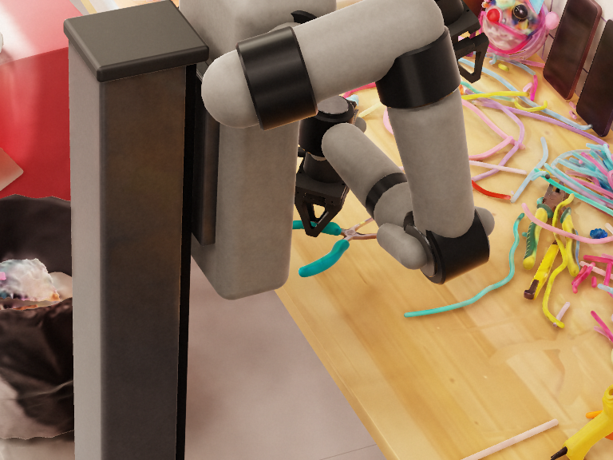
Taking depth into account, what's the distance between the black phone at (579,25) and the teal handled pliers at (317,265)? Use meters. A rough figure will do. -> 0.7 m
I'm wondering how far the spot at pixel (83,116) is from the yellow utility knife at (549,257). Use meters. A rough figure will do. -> 0.8 m
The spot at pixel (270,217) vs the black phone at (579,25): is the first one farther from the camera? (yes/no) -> no
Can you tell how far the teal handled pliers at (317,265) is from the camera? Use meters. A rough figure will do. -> 2.5 m
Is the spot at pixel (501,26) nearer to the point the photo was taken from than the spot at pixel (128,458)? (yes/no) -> no
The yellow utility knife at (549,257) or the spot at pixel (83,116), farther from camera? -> the yellow utility knife at (549,257)
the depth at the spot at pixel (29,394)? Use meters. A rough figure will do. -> 3.2 m
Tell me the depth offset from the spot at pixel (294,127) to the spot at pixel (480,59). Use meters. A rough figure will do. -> 0.5 m
